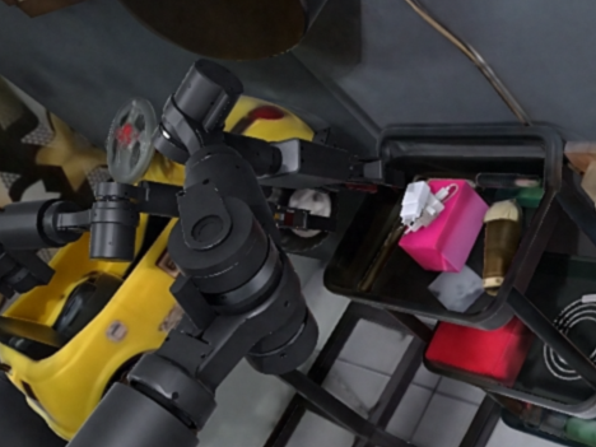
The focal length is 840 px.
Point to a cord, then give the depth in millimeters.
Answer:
(460, 46), 1098 millimeters

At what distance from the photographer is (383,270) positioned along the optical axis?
4.489 ft

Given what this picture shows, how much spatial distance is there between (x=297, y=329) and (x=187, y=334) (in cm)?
8.5

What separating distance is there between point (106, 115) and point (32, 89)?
31.6 centimetres

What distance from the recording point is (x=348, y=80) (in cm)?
136.3

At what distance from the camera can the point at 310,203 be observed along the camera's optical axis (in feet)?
4.952

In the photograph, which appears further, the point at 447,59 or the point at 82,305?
the point at 82,305

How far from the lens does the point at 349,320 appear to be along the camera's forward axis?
2.253 meters

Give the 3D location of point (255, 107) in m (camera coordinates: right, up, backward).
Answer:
(-0.080, 0.217, -1.565)

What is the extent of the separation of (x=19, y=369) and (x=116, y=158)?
16.44 inches

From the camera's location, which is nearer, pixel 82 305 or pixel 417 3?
pixel 417 3

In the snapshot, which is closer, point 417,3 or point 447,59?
point 417,3

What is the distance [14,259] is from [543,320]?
2.657 ft

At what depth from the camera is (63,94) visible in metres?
2.369

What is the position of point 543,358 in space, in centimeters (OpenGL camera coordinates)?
(41.8, -23.0, -141.5)

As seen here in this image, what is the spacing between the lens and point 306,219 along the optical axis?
50.47 inches

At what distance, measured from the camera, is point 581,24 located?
947 millimetres

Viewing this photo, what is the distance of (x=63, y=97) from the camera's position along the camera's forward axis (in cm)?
239.4
